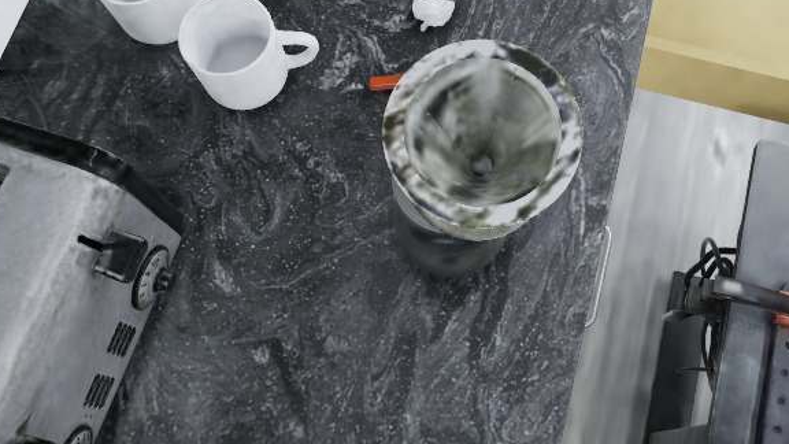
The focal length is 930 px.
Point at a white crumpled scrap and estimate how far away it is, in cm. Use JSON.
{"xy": [436, 7], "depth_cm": 87.6}
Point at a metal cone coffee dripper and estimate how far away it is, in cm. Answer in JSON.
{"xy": [458, 133], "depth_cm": 61.9}
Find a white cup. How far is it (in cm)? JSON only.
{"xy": [223, 65], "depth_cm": 85.3}
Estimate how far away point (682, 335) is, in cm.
155.9
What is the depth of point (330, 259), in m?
0.796
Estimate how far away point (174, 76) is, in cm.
85.5
